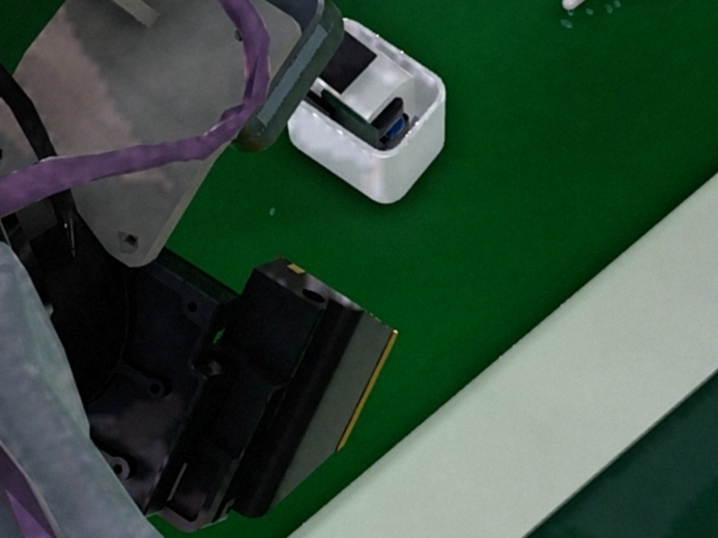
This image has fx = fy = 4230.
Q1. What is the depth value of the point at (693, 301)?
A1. 113.6 cm

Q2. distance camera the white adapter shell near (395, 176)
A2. 114.1 cm

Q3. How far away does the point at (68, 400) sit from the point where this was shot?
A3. 80.7 cm

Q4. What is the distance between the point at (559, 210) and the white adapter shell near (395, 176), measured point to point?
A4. 4.9 cm

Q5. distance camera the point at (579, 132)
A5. 116.7 cm

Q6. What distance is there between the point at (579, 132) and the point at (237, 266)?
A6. 10.2 cm

